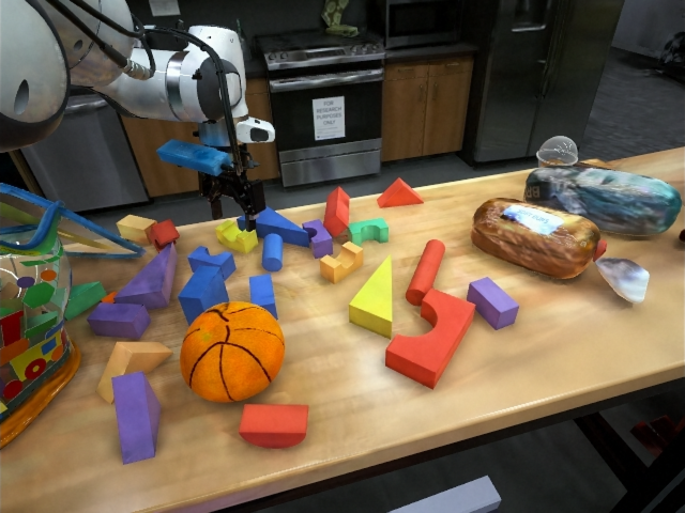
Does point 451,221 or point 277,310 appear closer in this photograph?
point 277,310

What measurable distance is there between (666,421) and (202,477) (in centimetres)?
146.8

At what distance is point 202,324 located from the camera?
52.3 centimetres

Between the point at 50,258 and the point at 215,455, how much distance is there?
1.096 feet

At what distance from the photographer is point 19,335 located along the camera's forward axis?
505 mm

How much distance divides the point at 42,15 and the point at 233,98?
0.391 m

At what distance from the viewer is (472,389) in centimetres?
55.6

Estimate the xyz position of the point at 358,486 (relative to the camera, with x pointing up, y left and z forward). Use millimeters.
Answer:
(-795, -54, 1421)

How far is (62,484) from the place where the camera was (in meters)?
0.477

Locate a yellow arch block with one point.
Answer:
[227,228]

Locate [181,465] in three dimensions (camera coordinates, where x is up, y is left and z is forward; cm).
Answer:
(-24.8, 19.1, 48.9)

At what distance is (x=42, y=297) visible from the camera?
0.518m

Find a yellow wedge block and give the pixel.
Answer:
(378,302)

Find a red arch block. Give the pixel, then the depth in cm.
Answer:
(429, 358), 55.2 cm

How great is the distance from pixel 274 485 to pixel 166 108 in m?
0.519

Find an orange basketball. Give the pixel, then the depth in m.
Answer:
(229, 371), 0.496 m

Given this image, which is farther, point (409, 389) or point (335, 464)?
point (409, 389)

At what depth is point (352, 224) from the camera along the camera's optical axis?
2.688 ft

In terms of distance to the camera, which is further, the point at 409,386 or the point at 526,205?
the point at 526,205

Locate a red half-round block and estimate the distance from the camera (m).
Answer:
(278, 425), 0.483 m

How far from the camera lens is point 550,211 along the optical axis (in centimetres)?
72.8

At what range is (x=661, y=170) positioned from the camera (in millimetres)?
1030
